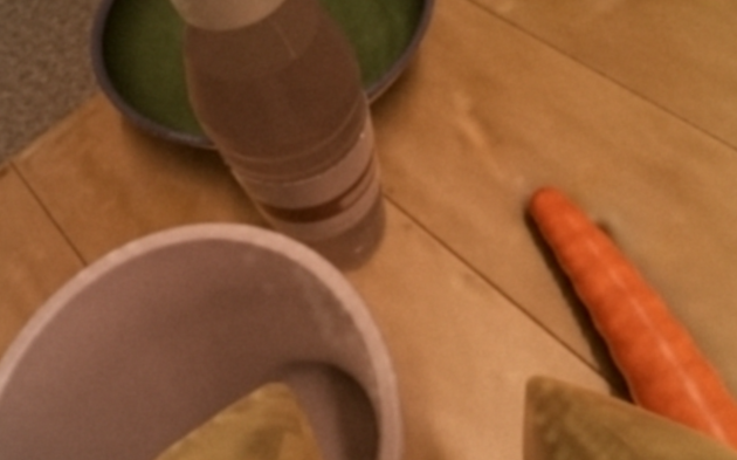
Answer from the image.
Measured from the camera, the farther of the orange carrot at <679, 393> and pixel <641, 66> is pixel <641, 66>.
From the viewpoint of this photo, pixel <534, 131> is 27.7 centimetres away.
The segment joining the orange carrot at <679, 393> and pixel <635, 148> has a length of 14.1 centimetres.
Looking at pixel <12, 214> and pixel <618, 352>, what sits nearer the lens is pixel <618, 352>.
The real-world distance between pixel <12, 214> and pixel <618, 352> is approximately 35.3 centimetres.
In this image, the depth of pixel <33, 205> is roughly 29.8 centimetres.
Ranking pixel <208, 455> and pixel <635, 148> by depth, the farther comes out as pixel <635, 148>.
